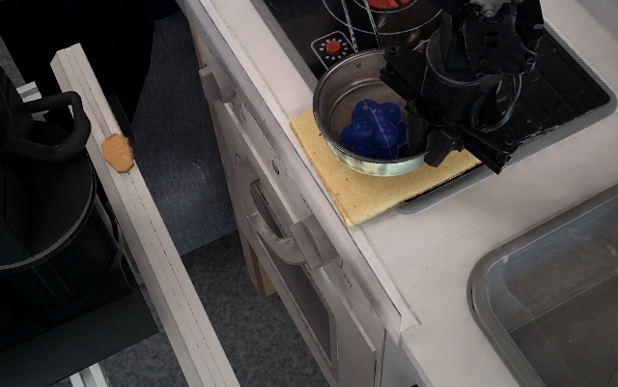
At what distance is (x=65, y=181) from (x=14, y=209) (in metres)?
0.046

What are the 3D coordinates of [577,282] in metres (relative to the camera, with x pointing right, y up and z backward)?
(0.197, -0.065, -0.586)

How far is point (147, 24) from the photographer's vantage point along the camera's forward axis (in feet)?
2.806

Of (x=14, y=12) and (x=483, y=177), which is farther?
(x=14, y=12)

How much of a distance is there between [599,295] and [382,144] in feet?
0.665

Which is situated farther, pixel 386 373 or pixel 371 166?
pixel 386 373

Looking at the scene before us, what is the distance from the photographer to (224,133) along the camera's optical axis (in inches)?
32.87

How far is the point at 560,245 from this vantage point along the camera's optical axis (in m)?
0.549

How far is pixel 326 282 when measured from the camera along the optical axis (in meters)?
0.680

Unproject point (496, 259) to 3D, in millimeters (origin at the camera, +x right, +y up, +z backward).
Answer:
(124, -44, -530)

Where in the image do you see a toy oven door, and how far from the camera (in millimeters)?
(322,305), 765 millimeters

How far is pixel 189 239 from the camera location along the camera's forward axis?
4.071ft

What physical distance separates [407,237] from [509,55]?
0.174m

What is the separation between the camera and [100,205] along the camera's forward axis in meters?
0.503

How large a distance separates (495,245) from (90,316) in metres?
0.273

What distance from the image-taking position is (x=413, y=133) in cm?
51.8

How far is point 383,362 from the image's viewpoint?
2.064 ft

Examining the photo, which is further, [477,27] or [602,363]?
[602,363]
